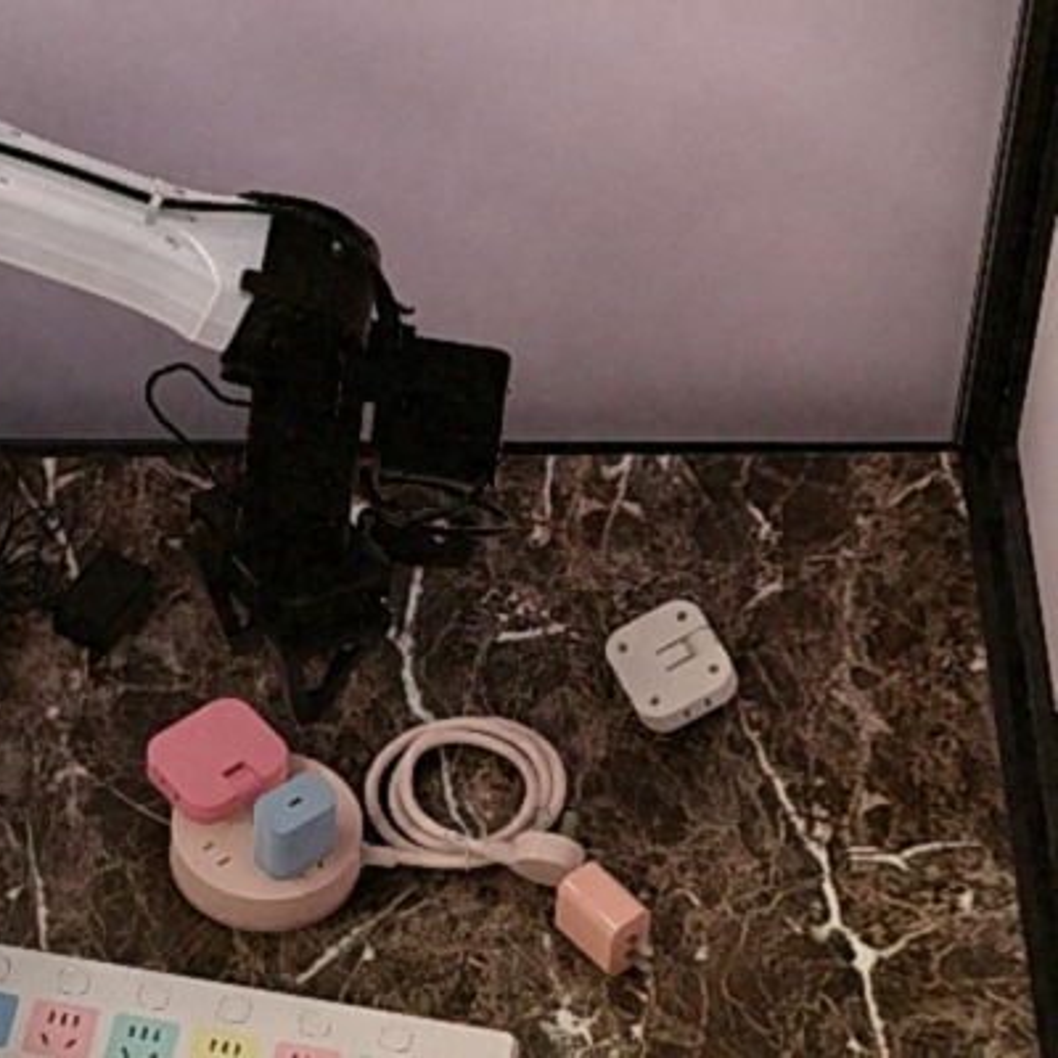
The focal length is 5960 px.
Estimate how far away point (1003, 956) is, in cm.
310.9
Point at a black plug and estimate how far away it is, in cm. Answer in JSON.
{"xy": [130, 585], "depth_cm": 323.3}
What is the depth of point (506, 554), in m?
3.289
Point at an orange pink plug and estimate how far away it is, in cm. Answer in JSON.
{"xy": [622, 929], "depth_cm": 306.8}
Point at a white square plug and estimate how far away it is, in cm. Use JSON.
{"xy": [667, 686], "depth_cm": 320.0}
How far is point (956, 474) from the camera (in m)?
3.333
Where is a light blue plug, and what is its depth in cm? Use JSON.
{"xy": [289, 808], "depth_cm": 307.6}
